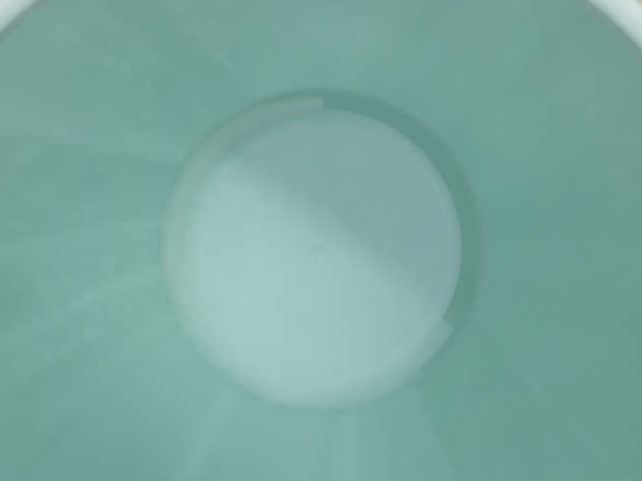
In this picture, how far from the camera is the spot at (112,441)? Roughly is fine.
Depth: 0.12 metres.
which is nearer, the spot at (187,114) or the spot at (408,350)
Going with the spot at (187,114).
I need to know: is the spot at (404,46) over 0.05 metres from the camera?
Yes.
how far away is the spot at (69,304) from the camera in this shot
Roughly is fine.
About 0.13 metres from the camera.
